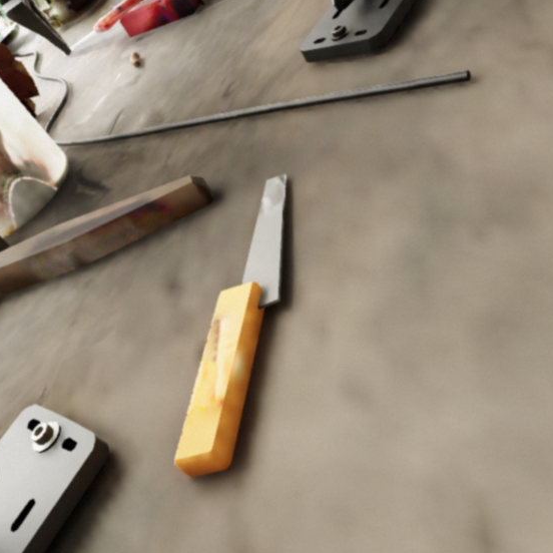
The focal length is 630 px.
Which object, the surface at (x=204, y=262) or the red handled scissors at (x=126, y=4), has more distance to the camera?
It would be the red handled scissors at (x=126, y=4).
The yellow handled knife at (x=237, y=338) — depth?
That's 28.5 cm.
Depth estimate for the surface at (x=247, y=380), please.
It's about 28.1 cm away.
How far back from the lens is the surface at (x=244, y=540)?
23.0 cm.
